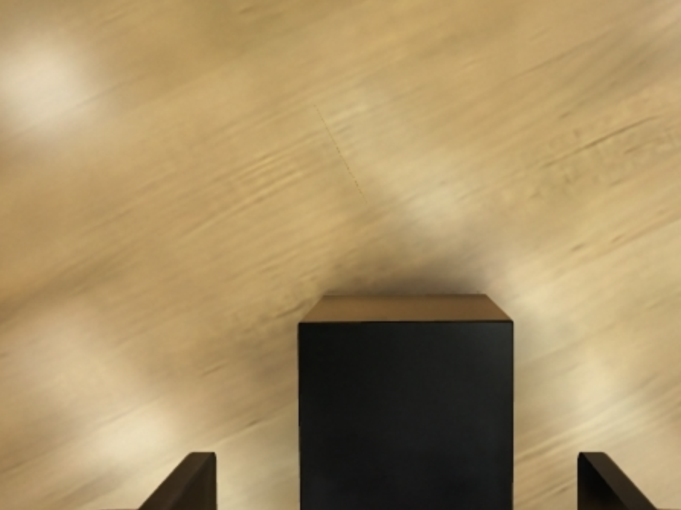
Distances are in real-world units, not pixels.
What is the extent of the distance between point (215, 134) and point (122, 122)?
3.7 centimetres

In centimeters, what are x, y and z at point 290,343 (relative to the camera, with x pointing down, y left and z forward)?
(3.6, 2.0, 28.1)

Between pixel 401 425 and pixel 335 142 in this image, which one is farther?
pixel 335 142

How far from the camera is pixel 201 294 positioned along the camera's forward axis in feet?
0.928

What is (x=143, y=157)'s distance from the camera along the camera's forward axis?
0.923 feet

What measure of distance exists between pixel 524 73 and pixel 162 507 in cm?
20.8

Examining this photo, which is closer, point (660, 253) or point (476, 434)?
point (476, 434)

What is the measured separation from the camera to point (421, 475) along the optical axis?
0.693 feet

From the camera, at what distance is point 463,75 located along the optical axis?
269 mm

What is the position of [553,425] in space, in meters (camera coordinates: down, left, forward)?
(0.069, -0.086, 0.275)

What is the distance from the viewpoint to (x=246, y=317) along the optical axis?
0.282 meters

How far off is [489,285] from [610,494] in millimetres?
142

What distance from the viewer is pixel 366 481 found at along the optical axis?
21.3 centimetres

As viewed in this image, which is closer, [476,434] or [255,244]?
[476,434]

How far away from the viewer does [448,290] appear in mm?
275

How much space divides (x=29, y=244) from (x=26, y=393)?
61mm

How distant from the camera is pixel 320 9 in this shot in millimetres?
272
